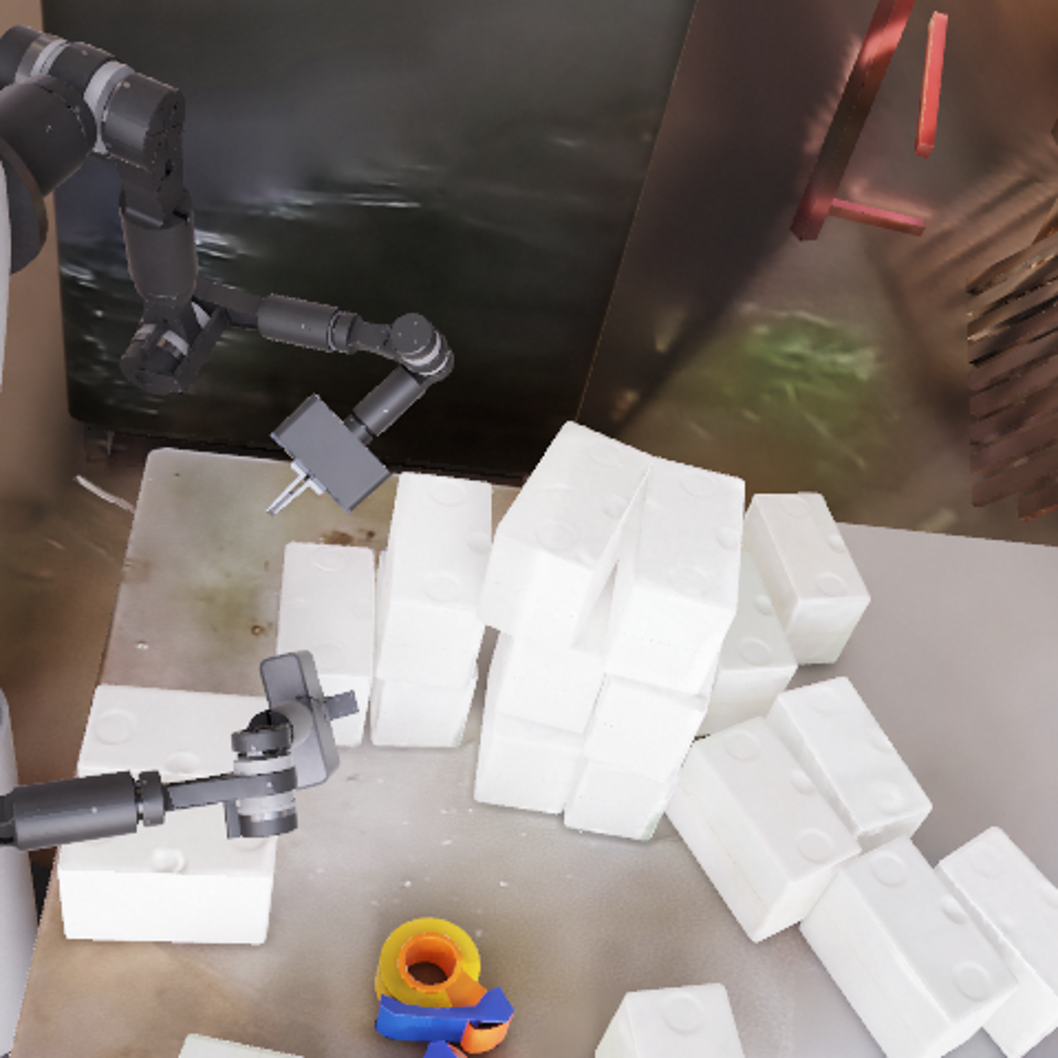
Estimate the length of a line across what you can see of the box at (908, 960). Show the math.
Actual span ≈ 25.1 cm
Edges: (837, 868), (968, 1037)
Apparent span = √((968 - 837)² + (1037 - 868)²) = 214 px
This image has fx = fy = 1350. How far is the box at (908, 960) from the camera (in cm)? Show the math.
Distance from the camera = focal length × actual span / apparent span = 1350 × 25.1 / 214 = 158.3 cm
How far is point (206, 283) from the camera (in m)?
1.817
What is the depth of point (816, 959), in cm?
173.3
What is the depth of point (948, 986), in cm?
157.3
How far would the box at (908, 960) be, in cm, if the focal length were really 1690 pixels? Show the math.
Distance from the camera = focal length × actual span / apparent span = 1690 × 25.1 / 214 = 198.2 cm
